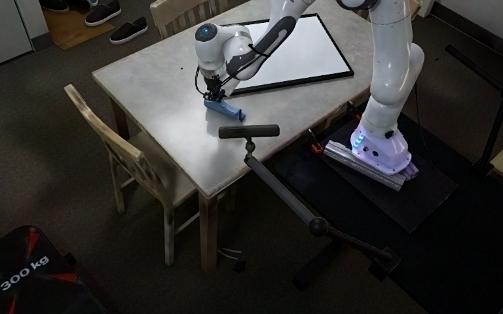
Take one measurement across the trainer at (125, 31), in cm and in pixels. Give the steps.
Real span ≈ 28.3 cm
Edge pixels: (110, 40), (146, 21)
Span in the image = sqrt((146 - 110)^2 + (40 - 21)^2) = 41 px
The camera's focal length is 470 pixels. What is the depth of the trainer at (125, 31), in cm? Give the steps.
Depth = focal length * real span / span in the image = 470 * 28.3 / 41 = 324.4 cm
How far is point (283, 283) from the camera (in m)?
2.208
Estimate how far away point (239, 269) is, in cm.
220.6
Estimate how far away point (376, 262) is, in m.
1.467
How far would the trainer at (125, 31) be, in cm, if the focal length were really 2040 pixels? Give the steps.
Depth = focal length * real span / span in the image = 2040 * 28.3 / 41 = 1408.1 cm
